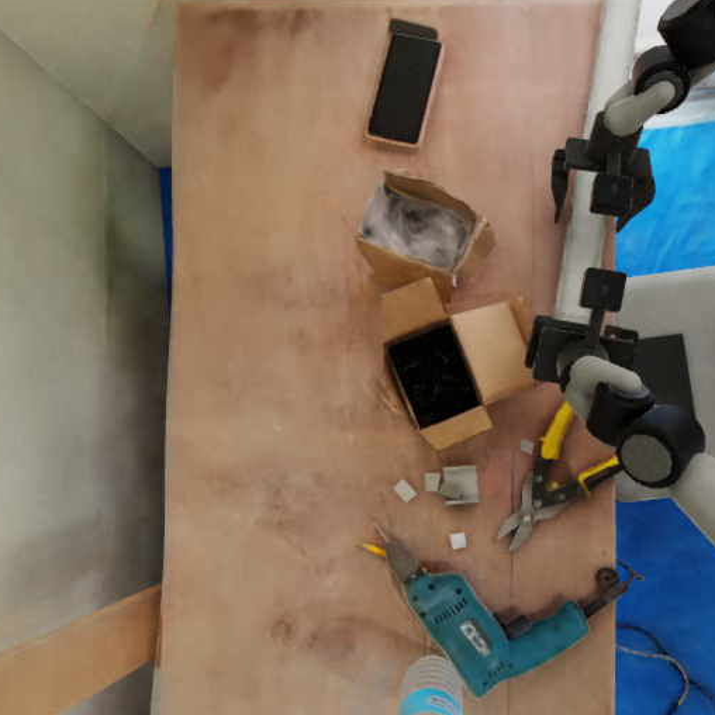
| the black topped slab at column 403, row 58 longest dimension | 16.0 cm |
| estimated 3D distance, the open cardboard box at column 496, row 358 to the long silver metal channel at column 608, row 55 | 46.4 cm |
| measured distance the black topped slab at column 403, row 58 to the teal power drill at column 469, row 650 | 79.2 cm |
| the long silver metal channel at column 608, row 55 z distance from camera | 95.0 cm |
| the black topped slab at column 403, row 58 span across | 7.8 cm |
